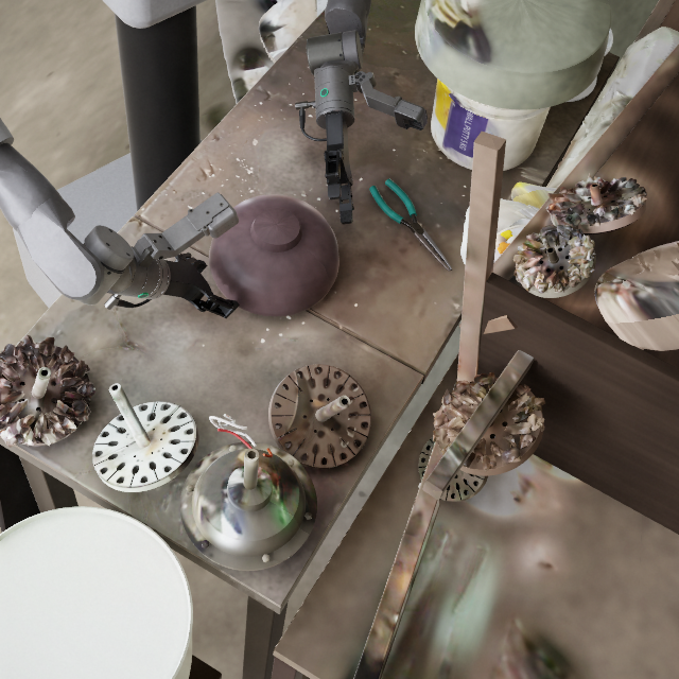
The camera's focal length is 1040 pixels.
1. How much distance separates the camera from the white slotted disc at x=123, y=455? In metres, please.
1.31
2. From the camera, how far is the jagged round disc at x=54, y=424? In metres, please.
1.32
3. Say the depth of the brown slotted disc at x=332, y=434. In metres, please.
1.36
4. Depth reading at the purple rounded shell at x=270, y=248? In metres, please.
1.43
5. Range to the motor housing at x=236, y=514? In metres, please.
1.22
6. depth from camera for the needle nose pliers at x=415, y=227
In metres, please.
1.57
7. Please report the distance between the lens and the point at x=469, y=233. In metres, please.
1.24
8. closer to camera: the point at x=119, y=636 or the point at x=464, y=98?
point at x=119, y=636
